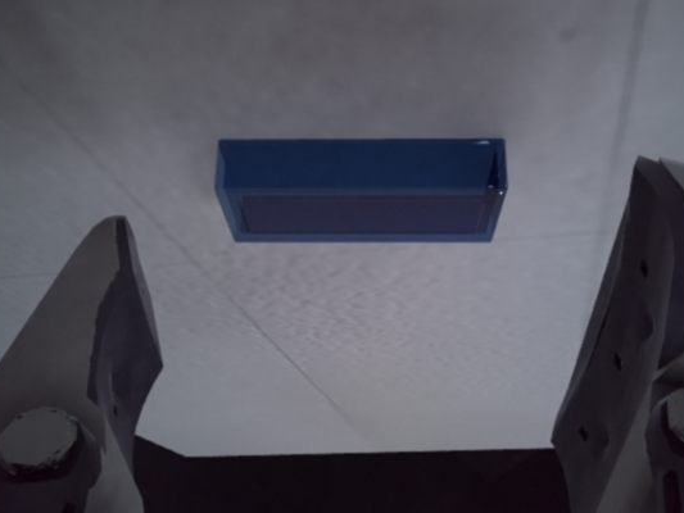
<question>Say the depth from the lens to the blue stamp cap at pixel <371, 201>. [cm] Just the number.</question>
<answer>13.3</answer>
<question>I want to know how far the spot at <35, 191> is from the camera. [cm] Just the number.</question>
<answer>15.3</answer>
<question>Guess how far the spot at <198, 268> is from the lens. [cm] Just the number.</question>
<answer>18.7</answer>
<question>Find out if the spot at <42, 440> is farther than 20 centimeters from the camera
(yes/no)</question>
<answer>No.</answer>
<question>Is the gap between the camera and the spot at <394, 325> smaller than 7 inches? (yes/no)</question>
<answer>No.</answer>
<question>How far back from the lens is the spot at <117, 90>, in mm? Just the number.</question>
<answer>123</answer>
